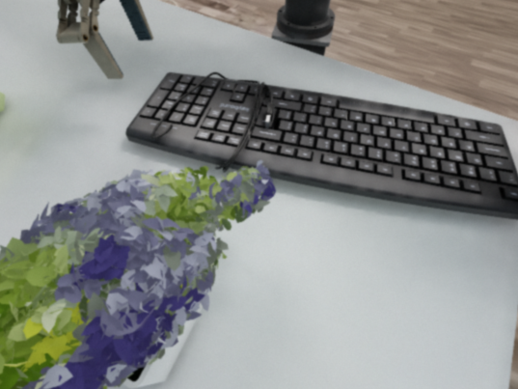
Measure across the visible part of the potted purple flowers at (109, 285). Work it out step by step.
True size: about 9.2 cm
Endpoints: (103, 187), (117, 386)
Size in pixels = sqrt((117 - 103)^2 + (386 - 187)^2) = 199 px
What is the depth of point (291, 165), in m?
0.328
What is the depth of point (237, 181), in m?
0.220
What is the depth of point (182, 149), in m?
0.346
